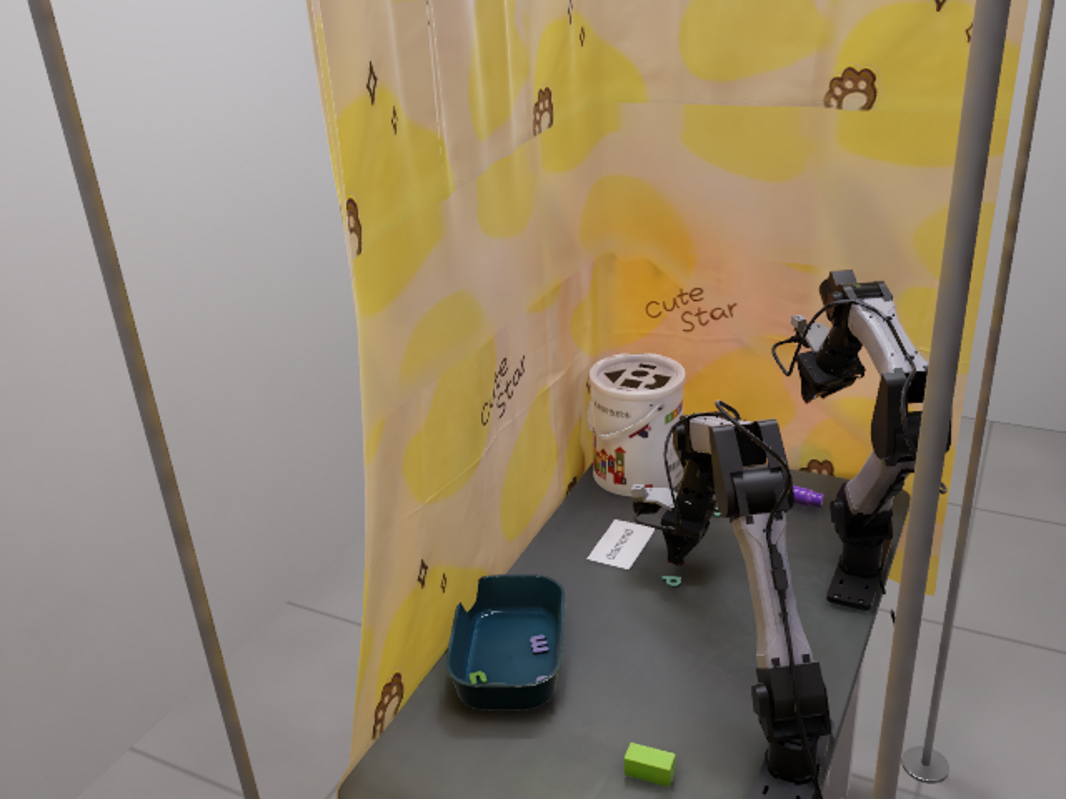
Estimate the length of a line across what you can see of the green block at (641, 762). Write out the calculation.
Real size ≈ 6.5 cm
Edge pixels: (624, 758), (674, 770)
Apparent size = sqrt((674 - 624)^2 + (770 - 758)^2) = 51 px
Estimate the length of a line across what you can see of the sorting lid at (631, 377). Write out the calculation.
Real size ≈ 17.7 cm
Edge pixels: (589, 377), (684, 377)
Apparent size = 684 - 589 = 95 px
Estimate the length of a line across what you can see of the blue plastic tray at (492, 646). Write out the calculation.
Real size ≈ 17.1 cm
Edge pixels: (448, 642), (562, 642)
Apparent size = 562 - 448 = 114 px
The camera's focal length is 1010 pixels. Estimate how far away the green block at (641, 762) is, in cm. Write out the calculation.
Distance from the camera = focal length * real size / apparent size = 1010 * 6.5 / 51 = 128.7 cm
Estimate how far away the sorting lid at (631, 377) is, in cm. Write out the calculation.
Distance from the camera = focal length * real size / apparent size = 1010 * 17.7 / 95 = 188.2 cm
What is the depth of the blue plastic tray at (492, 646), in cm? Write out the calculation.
Distance from the camera = focal length * real size / apparent size = 1010 * 17.1 / 114 = 151.5 cm
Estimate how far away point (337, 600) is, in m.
2.902
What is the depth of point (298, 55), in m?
2.592
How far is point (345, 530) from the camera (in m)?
3.114
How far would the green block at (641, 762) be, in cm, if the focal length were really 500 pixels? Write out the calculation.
Distance from the camera = focal length * real size / apparent size = 500 * 6.5 / 51 = 63.7 cm
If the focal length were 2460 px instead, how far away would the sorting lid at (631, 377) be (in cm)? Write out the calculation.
Distance from the camera = focal length * real size / apparent size = 2460 * 17.7 / 95 = 458.3 cm
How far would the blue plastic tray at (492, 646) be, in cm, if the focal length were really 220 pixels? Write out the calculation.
Distance from the camera = focal length * real size / apparent size = 220 * 17.1 / 114 = 33.0 cm
